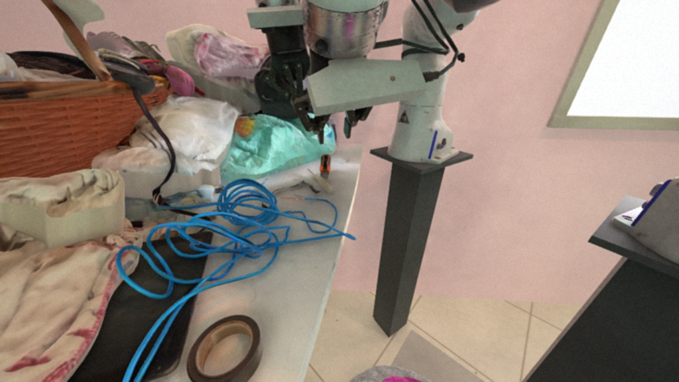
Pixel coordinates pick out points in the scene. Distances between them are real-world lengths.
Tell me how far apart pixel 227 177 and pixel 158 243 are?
196mm

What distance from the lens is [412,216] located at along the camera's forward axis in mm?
689

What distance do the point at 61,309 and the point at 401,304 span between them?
3.145 feet

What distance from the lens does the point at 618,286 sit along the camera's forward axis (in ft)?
1.151

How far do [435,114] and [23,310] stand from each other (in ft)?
2.288

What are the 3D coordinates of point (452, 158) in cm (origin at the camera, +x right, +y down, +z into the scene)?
(32.3, -9.4, 62.5)

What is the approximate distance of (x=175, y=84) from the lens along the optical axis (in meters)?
0.457

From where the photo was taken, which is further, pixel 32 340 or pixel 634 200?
pixel 634 200

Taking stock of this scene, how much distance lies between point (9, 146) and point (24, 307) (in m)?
0.205

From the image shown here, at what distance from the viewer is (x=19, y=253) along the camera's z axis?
0.215 metres

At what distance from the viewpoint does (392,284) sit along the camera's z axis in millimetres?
873

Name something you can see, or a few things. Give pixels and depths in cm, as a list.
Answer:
- black tape roll (250, 359): 17.2 cm
- pink rounded block (178, 77): 44.5 cm
- pink fabric (215, 51): 50.2 cm
- black sandal (136, 79): 34.5 cm

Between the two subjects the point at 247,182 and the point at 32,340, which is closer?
the point at 32,340

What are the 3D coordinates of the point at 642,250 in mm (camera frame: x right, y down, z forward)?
(406, 79, 292)

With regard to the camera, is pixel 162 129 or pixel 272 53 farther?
pixel 272 53

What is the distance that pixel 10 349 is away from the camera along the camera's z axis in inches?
6.64

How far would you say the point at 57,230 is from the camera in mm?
227

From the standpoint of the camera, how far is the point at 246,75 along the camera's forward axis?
563 millimetres
